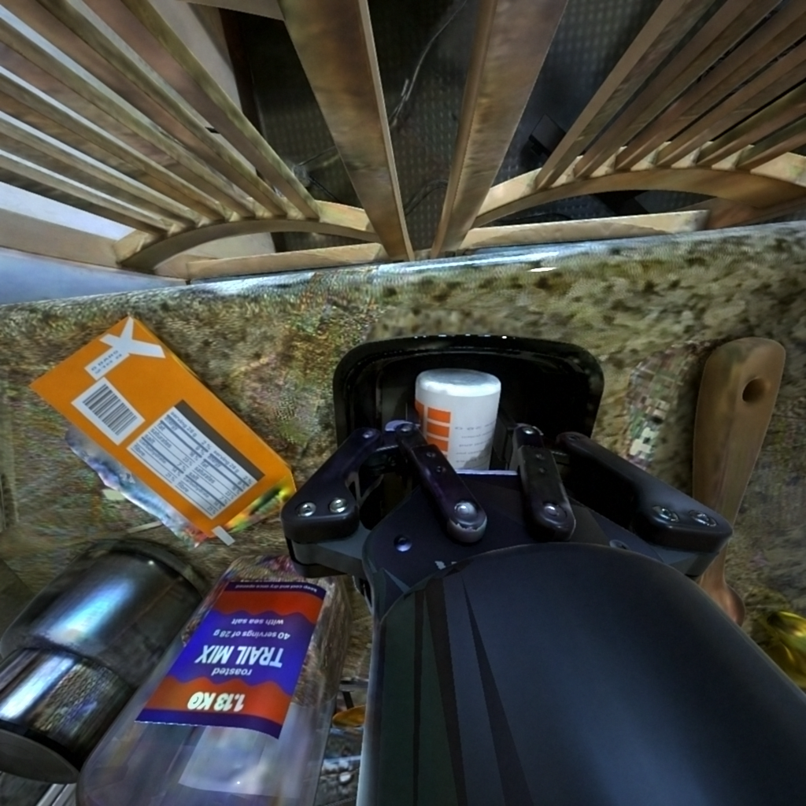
Is 10 cm more than the distance from the fingertips to the wooden chair located at (497,44)? (Y/N) N
